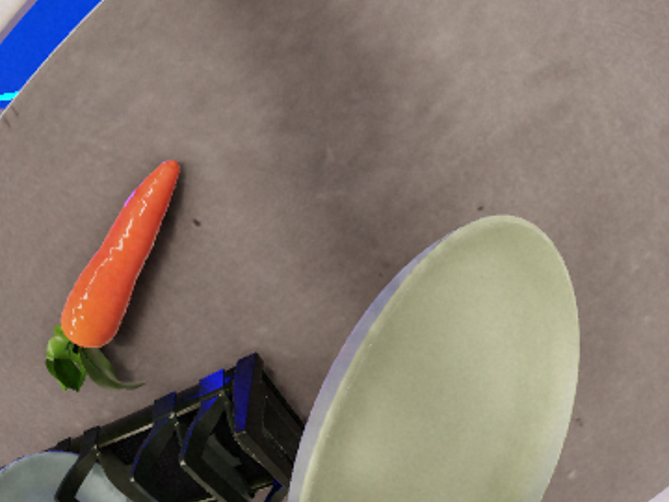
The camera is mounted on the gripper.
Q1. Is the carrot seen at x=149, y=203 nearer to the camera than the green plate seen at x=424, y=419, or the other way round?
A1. green plate

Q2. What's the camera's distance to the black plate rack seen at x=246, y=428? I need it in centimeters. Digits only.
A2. 22.2

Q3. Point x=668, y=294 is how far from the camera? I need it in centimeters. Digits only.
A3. 30.2

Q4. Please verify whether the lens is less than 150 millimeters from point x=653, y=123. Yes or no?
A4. no

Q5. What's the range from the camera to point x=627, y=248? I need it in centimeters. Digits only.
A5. 28.4

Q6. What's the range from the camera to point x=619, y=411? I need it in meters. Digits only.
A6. 0.343

